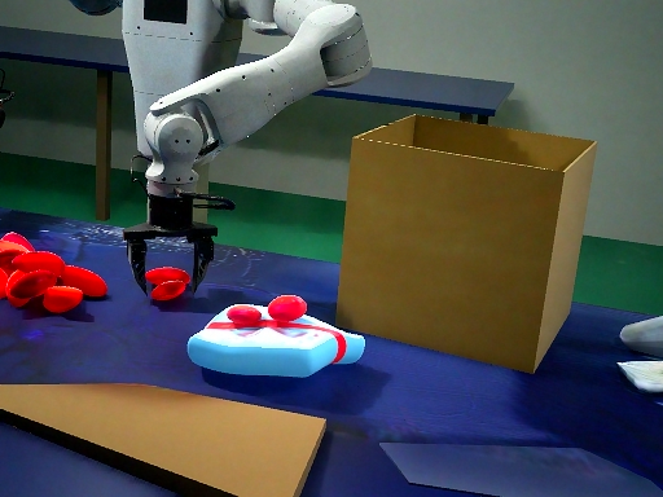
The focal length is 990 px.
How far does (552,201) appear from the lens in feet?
4.466

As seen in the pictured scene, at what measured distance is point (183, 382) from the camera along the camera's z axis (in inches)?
51.74

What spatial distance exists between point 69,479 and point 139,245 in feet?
1.781

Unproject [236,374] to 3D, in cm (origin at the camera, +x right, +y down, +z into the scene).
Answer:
(-13.0, 17.3, 135.1)

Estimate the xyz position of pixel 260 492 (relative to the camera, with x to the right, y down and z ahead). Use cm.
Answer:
(-7.3, 25.2, 102.1)

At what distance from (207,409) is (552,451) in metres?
0.425

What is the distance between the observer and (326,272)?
180.8 cm

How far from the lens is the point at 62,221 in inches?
77.92

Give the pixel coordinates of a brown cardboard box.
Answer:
(447,196)

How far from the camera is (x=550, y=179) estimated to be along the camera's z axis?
1.355 m

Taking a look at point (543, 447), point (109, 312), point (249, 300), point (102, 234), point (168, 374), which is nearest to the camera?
point (543, 447)

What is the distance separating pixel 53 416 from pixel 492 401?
572 mm

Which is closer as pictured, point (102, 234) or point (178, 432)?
point (178, 432)

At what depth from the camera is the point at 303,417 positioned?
121.6 cm

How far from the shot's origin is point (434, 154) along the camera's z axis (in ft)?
4.643

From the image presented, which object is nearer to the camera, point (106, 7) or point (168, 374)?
point (168, 374)

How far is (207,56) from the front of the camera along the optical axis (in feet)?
6.125

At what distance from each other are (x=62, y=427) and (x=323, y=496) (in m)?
0.311
